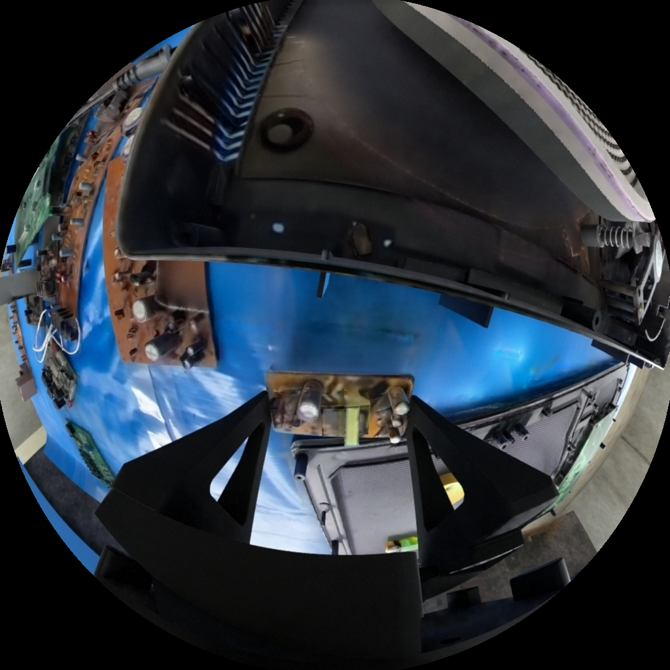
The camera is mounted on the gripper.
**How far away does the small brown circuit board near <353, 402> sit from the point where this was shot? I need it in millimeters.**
About 89 mm

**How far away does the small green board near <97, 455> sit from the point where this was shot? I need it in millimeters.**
About 170 mm

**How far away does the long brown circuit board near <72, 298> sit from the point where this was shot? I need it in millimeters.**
About 106 mm

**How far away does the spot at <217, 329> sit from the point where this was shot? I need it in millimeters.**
About 116 mm

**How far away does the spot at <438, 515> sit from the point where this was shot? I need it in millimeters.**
About 69 mm

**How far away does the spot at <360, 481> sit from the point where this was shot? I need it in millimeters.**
About 145 mm

